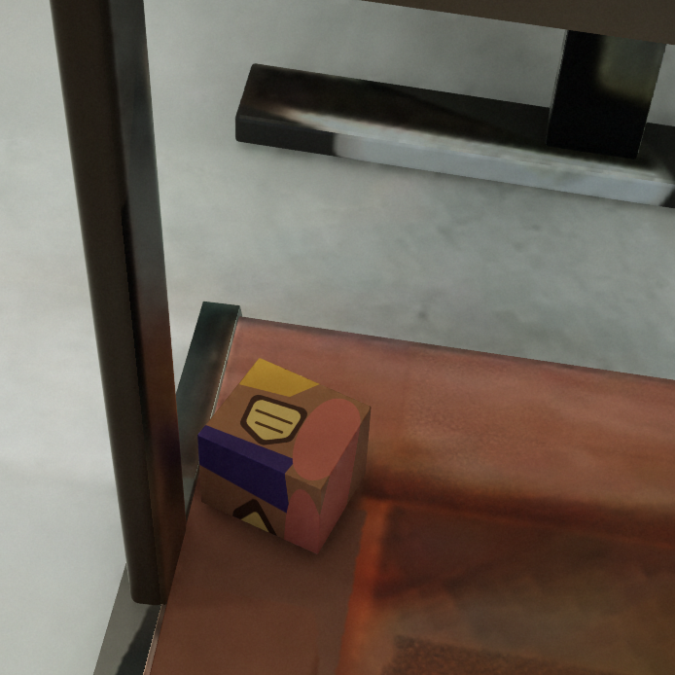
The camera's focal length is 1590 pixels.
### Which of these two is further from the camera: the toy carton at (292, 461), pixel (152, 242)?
The toy carton at (292, 461).

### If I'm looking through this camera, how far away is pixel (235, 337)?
1132 mm.

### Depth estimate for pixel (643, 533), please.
1039 mm.

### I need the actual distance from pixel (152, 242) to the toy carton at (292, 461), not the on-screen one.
225 mm.

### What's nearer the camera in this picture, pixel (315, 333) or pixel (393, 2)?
Pixel (393, 2).

